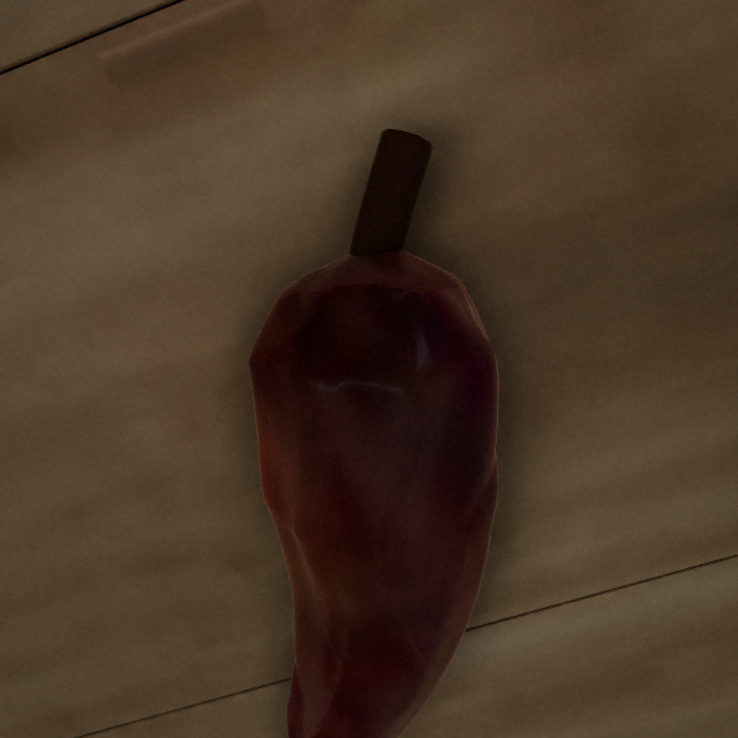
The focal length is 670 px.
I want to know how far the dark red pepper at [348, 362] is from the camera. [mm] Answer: 114 mm
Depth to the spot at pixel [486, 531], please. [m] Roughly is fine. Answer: 0.13 m
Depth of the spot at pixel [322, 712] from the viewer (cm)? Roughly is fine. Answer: 15 cm
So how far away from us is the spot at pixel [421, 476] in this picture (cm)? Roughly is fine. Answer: 12 cm
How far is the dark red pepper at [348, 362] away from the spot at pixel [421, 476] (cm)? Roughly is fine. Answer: 2 cm
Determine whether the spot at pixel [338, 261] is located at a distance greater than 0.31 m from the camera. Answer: no
